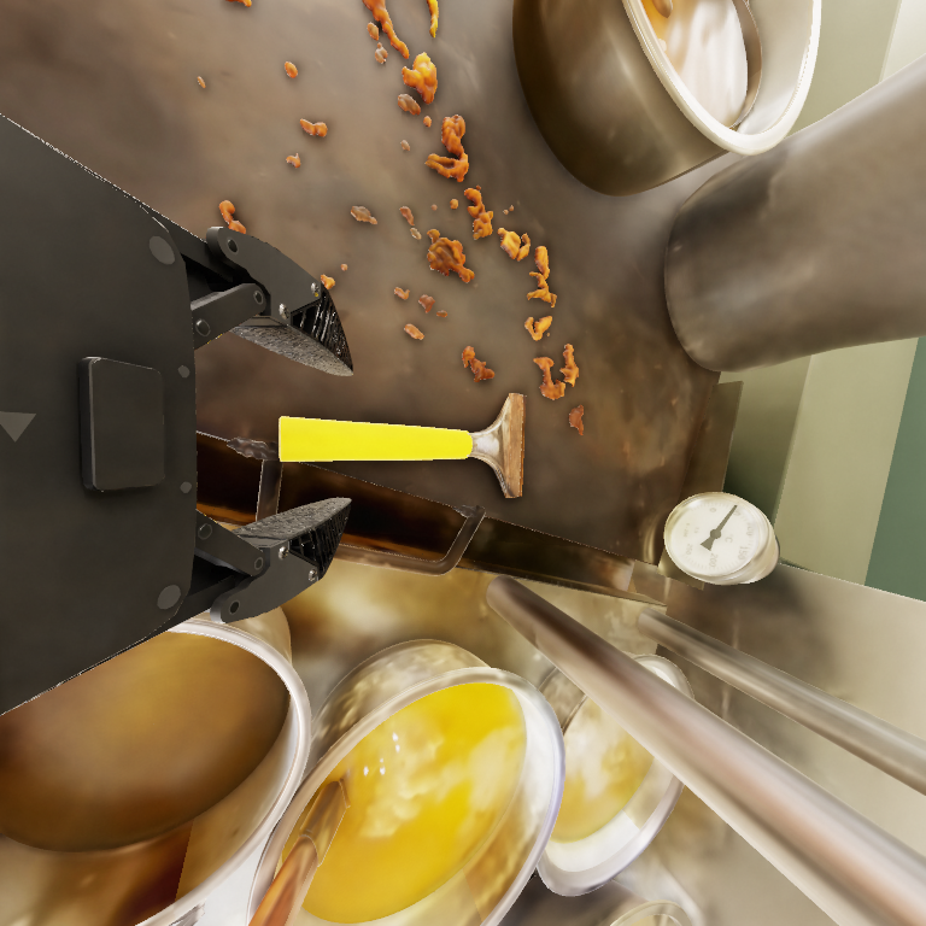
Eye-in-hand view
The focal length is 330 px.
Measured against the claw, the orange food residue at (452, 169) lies right.
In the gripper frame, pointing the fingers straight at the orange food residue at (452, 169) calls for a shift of 5 cm to the right and 22 cm up.
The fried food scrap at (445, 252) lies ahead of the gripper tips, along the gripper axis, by 9 cm.
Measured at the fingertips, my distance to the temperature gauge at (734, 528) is 36 cm.
